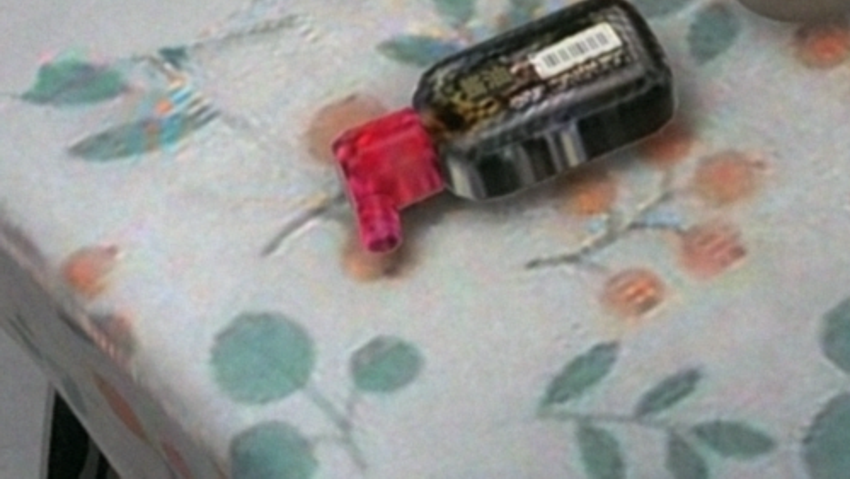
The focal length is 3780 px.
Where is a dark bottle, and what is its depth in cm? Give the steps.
Pixel: (595, 82)
Edge pixels: (432, 145), (662, 48)
Size in pixels = √((662 − 432)² + (145 − 48)²) = 250 px
True size ≈ 7.8 cm
Distance from the camera = focal length × true size / size in pixels = 3780 × 7.8 / 250 = 117.9 cm
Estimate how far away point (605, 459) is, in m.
1.119
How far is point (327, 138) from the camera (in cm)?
120.3
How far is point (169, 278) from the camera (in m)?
1.174
